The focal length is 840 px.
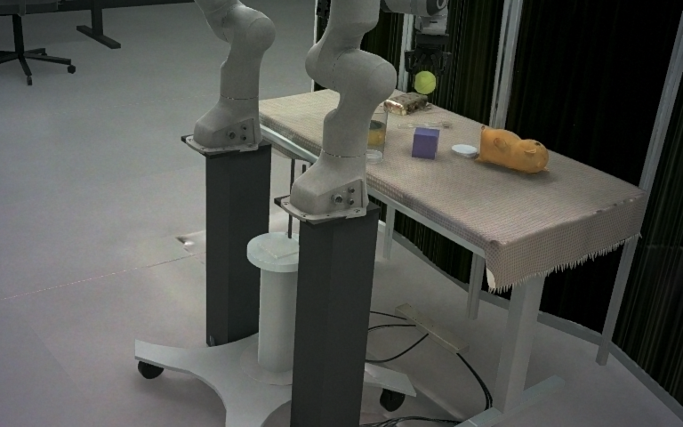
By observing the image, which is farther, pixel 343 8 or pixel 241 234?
pixel 241 234

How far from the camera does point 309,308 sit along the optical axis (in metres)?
2.178

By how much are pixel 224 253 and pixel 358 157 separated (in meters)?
0.698

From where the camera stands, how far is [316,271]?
211.7 centimetres

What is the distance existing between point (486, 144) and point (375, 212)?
49.2 cm

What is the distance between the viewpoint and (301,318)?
2.222 m

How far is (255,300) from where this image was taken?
103.46 inches

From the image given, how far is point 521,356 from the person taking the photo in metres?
2.416

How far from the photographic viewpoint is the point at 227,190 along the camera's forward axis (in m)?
2.416

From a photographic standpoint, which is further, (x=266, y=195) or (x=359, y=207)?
(x=266, y=195)

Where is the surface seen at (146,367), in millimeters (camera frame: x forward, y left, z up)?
(2531, 591, -467)

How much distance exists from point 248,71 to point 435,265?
1.167m

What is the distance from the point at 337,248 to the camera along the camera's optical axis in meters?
2.045

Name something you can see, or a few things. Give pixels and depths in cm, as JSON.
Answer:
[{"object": "wrapped package", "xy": [406, 102], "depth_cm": 277.3}, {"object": "purple cube", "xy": [425, 149], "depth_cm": 240.8}, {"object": "orange plush toy", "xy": [518, 159], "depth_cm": 232.7}]

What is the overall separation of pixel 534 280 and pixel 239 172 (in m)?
0.884

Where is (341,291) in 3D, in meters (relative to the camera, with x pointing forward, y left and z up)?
(2.112, -0.001, -0.197)

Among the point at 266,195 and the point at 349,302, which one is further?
the point at 266,195

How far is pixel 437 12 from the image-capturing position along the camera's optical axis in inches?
90.76
